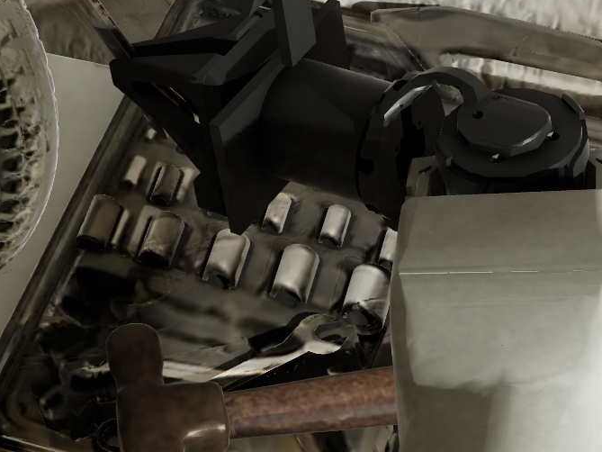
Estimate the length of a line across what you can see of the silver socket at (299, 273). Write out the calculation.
Actual size ≈ 2.0 cm
Opposite edges: (278, 267), (313, 278)
Size in pixels = √((313 - 278)² + (278 - 267)²) = 37 px
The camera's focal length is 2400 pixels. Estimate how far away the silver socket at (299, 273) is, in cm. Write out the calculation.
Depth = focal length · actual size / size in pixels = 2400 · 2.0 / 37 = 129.7 cm
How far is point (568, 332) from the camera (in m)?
0.923
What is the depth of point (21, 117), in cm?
98.7
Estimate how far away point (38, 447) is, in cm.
117.1
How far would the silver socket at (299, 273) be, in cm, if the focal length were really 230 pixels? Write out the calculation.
Depth = focal length · actual size / size in pixels = 230 · 2.0 / 37 = 12.4 cm
